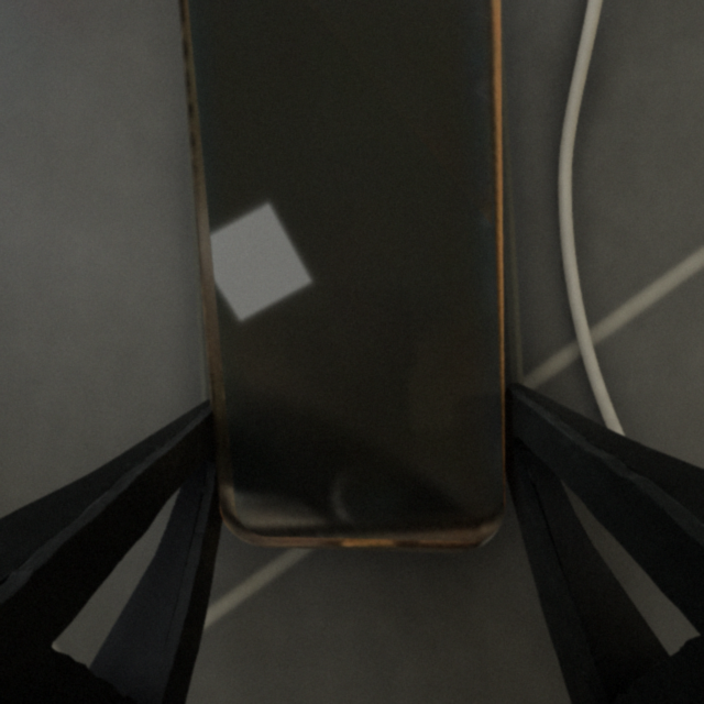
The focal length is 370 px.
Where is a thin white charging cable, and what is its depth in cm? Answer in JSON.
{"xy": [565, 178], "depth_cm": 10.7}
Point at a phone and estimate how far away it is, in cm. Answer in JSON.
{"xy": [400, 167], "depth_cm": 8.5}
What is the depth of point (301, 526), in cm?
8.8
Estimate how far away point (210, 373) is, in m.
0.09
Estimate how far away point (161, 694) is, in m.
0.07
